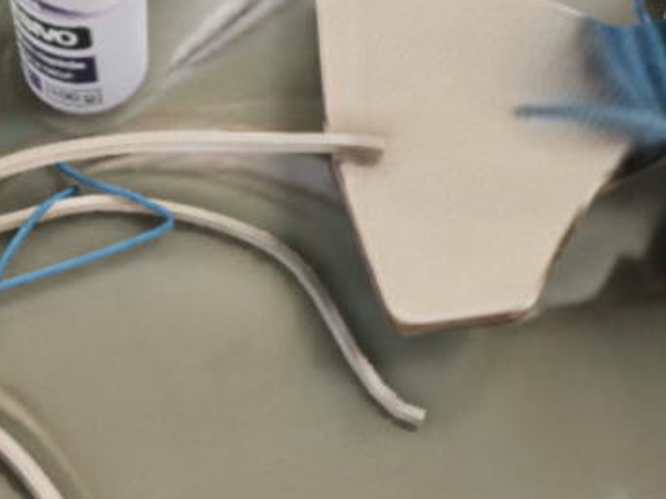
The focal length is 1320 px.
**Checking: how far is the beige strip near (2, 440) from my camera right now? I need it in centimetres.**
47 centimeters

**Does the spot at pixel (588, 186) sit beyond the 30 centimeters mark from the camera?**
yes

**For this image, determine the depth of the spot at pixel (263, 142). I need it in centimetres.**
48 centimeters

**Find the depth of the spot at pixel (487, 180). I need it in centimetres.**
49 centimeters

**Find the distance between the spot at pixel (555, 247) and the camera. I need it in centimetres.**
48 centimeters

